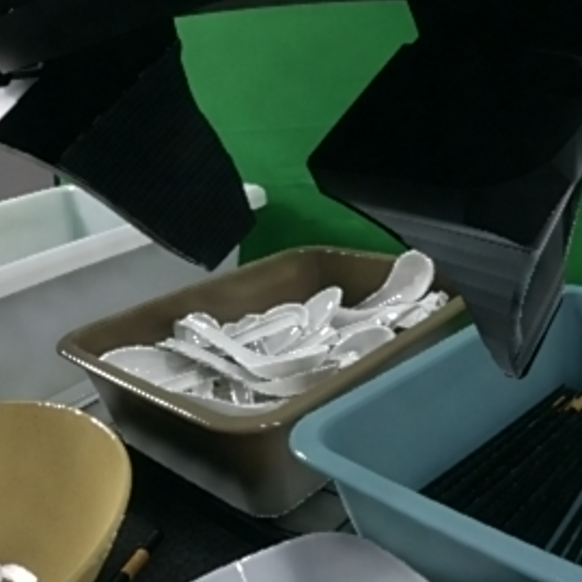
The white spoon at (251, 361) is how far from the spot at (1, 384)? Report lengths in mm. Don't use digits.
Answer:
two hundred five millimetres
Give the depth of the spot at (505, 509) relative to the camera. Report lengths in mm. Don't use digits.
Answer:
three hundred nineteen millimetres
How far from the camera would you say the white spoon at (251, 361) is? Report lengths in mm. Don't use digits.
Answer:
four hundred thirty-four millimetres
